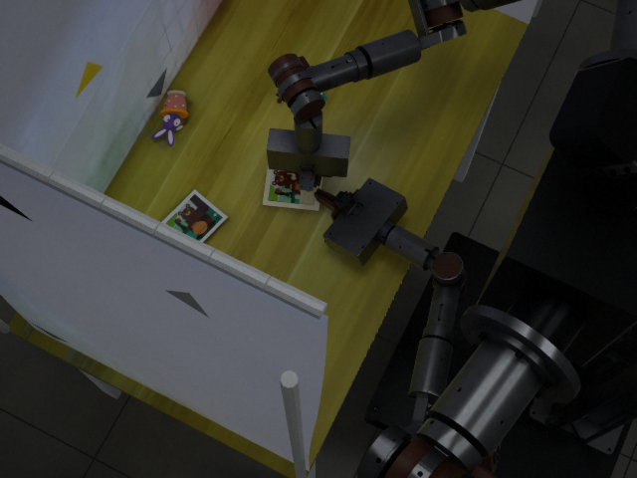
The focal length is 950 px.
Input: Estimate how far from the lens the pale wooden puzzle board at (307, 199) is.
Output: 1.8m.
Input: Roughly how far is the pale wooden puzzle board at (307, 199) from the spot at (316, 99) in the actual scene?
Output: 0.3m.
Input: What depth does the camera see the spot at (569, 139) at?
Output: 1.1m.
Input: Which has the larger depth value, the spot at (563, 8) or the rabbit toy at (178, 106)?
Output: The spot at (563, 8).
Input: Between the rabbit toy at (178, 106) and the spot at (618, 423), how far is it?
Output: 1.0m.
